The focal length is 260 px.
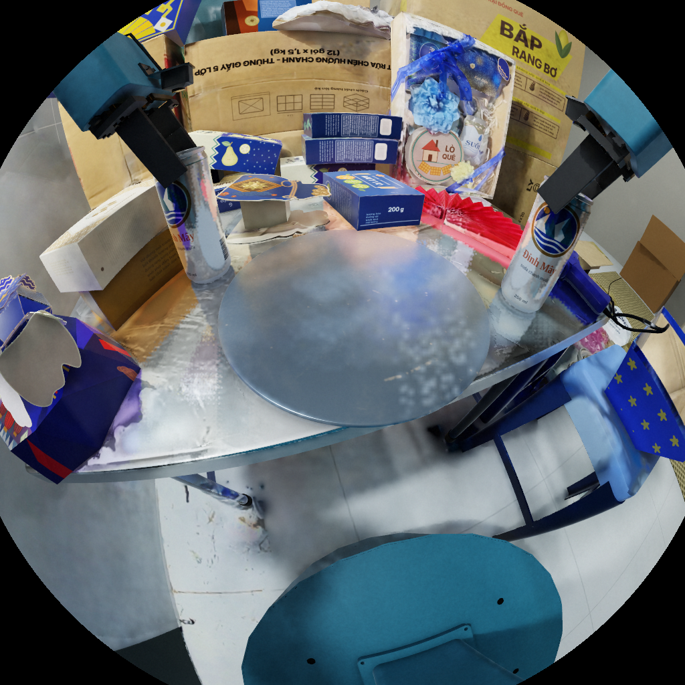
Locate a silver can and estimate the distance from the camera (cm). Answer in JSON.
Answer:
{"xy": [183, 216], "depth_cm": 18.4}

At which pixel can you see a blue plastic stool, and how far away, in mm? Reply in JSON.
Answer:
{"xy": [616, 465], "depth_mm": 223}

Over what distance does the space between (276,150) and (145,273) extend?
0.279 m

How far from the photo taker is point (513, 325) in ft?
0.714

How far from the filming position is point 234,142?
0.998ft

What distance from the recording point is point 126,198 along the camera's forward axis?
0.579 feet

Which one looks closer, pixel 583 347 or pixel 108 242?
pixel 108 242

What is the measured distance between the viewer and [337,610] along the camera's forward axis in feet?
0.795

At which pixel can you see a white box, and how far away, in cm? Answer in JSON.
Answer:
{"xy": [117, 242], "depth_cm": 16.4}

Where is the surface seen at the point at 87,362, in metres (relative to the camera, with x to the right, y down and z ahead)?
(-0.191, 0.015, 0.132)

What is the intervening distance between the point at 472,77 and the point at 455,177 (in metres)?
0.230

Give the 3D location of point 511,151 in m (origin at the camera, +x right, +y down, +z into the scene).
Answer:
(0.453, -0.512, 0.476)

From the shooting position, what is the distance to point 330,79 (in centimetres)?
32.1

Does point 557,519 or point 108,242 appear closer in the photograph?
point 108,242

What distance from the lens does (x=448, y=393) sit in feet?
0.549

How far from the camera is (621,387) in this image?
0.252m

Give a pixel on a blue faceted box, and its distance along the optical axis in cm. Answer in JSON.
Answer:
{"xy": [45, 336], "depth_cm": 8.7}

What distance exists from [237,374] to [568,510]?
0.599 m

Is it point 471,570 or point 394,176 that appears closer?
point 471,570

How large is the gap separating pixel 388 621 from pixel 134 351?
477mm

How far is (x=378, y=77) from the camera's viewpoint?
0.332 metres
